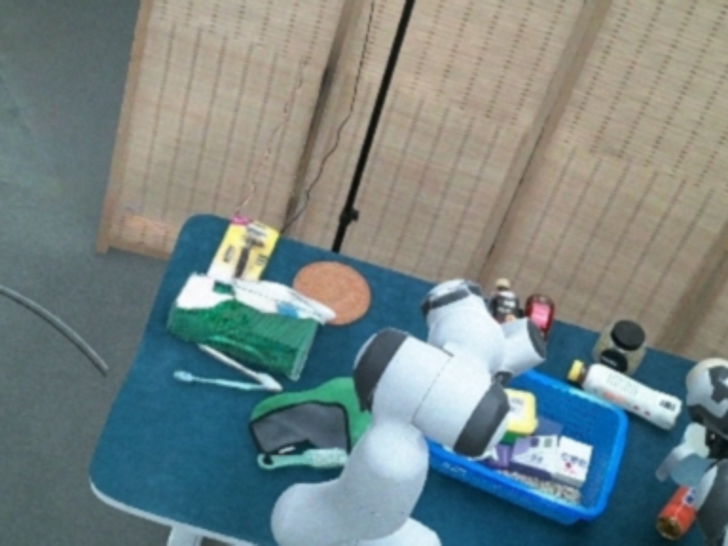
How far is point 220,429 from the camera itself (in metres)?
2.81

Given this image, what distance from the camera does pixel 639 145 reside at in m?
3.44

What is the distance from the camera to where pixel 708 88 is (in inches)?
129.69

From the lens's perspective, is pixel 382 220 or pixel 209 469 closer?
pixel 209 469

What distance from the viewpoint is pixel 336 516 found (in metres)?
2.20

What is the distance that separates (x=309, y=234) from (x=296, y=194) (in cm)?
13.8

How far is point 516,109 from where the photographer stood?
11.357 feet

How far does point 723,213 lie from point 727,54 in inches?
16.69

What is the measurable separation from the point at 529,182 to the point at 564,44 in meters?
0.39

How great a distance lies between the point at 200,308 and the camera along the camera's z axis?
2.87 meters

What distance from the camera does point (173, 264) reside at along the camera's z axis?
3037 millimetres

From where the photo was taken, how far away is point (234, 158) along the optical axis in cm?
370.7

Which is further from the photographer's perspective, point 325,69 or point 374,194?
point 374,194

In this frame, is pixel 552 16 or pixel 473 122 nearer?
pixel 552 16

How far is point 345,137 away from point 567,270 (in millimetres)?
622

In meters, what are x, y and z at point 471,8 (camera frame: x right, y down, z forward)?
(0.223, -0.551, 3.295)

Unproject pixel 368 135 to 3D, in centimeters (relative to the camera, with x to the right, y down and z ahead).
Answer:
(1.0, -28.1, 322.4)

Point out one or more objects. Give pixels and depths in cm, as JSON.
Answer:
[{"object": "white bottle", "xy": [632, 391], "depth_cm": 301.0}, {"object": "light green cleaning brush", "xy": [338, 461], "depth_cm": 279.2}, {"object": "blue basket", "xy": [596, 486], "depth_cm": 282.5}, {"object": "pale utensil", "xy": [234, 383], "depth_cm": 286.8}]
